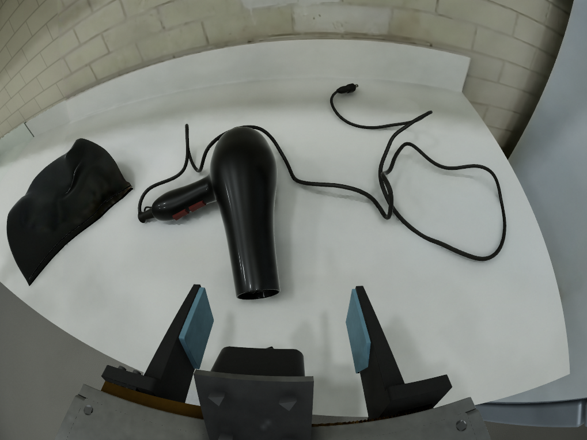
Which is the more faraway one, the black hair dryer power cord at (347, 88) or the black bag at (99, 184)? Answer: black hair dryer power cord
The black hair dryer power cord at (347, 88) is how far from the black bag at (99, 184)? (in millimetres) Answer: 501
Depth estimate for the spot at pixel (132, 53), please. (in millimetres) Answer: 497
Guess how far the spot at pixel (59, 360) is from the lens. (in millimetres) Answer: 954
I'd like the distance from the camera to the spot at pixel (56, 221). (in millimetres) Answer: 308
i need the depth for the spot at pixel (309, 0)
(in millimetres) Answer: 394
Measure how much further back the spot at pixel (422, 115) is relative to the spot at pixel (318, 342). (in millimetres) Answer: 79
At what distance from the camera does the spot at pixel (72, 97) appear? (in millimetres) Answer: 590
